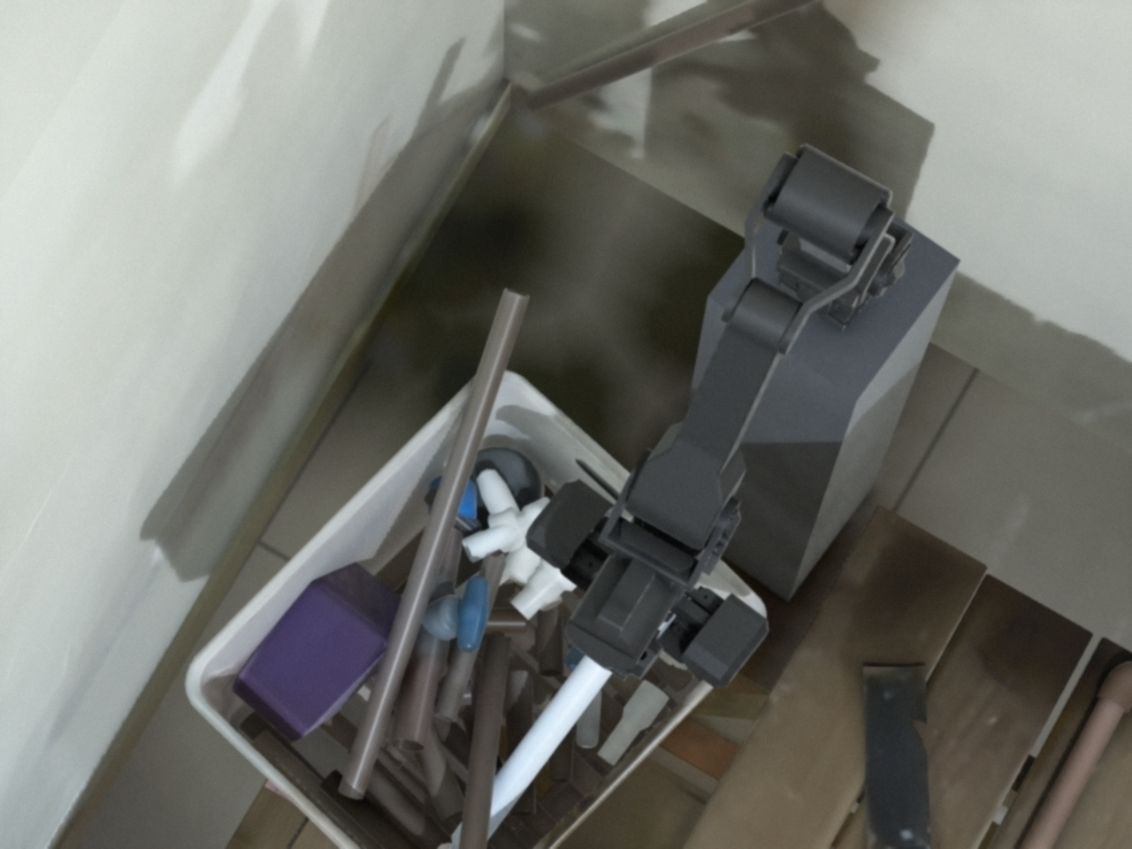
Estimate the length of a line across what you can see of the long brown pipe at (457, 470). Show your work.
Physical span ≈ 41.6 cm
Opposite edges: (349, 796), (517, 292)
Apparent span = √((517 - 349)² + (796 - 292)²) = 531 px
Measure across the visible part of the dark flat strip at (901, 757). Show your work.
Physical span ≈ 4.6 cm
Opposite edges: (865, 758), (927, 757)
Apparent span = √((927 - 865)² + (758 - 757)²) = 62 px
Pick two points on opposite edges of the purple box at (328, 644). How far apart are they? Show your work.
Physical span ≈ 14.4 cm
Opposite edges: (266, 719), (381, 581)
Apparent span = √((381 - 266)² + (719 - 581)²) = 180 px
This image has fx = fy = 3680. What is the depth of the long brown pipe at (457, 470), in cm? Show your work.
Distance from the camera = focal length × physical span / apparent span = 3680 × 41.6 / 531 = 288.3 cm
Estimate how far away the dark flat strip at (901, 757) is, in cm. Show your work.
Distance from the camera = focal length × physical span / apparent span = 3680 × 4.6 / 62 = 273.0 cm
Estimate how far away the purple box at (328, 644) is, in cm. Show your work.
Distance from the camera = focal length × physical span / apparent span = 3680 × 14.4 / 180 = 294.4 cm
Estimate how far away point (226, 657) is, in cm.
282.1
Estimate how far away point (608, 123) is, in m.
3.49
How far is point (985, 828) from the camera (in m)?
2.71
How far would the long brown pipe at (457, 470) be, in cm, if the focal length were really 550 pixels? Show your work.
Distance from the camera = focal length × physical span / apparent span = 550 × 41.6 / 531 = 43.1 cm
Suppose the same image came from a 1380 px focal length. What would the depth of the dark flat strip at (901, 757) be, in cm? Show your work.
Distance from the camera = focal length × physical span / apparent span = 1380 × 4.6 / 62 = 102.4 cm
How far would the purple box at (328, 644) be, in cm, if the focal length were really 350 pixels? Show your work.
Distance from the camera = focal length × physical span / apparent span = 350 × 14.4 / 180 = 28.0 cm
